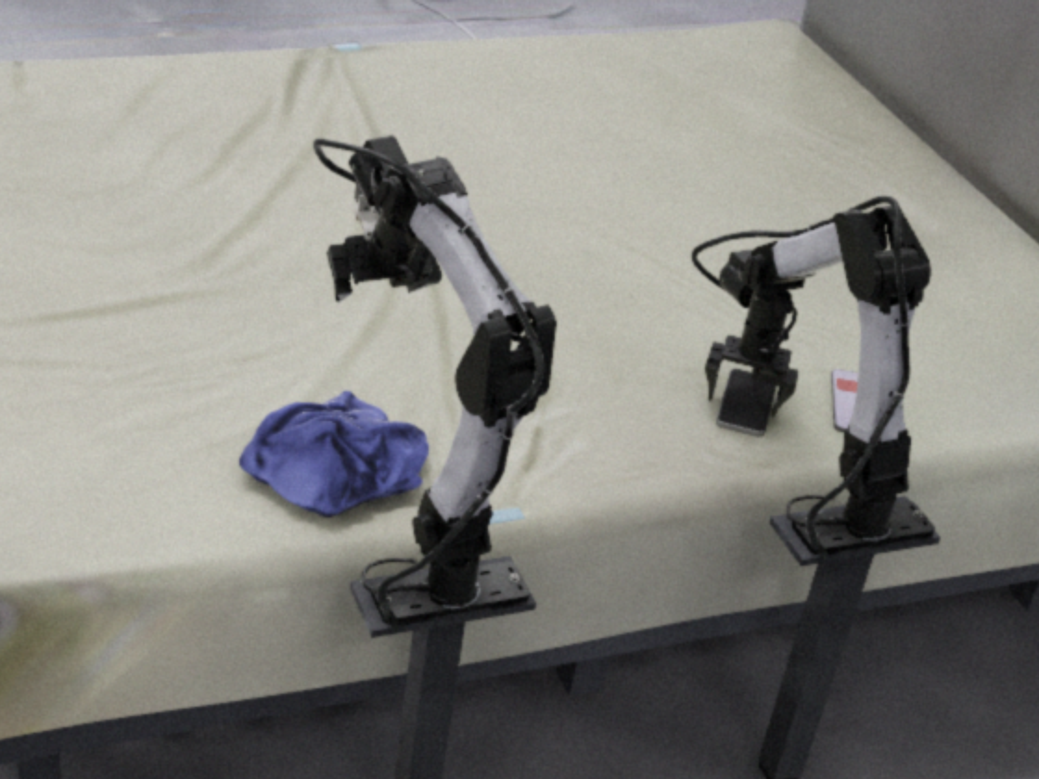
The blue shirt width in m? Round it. 0.2
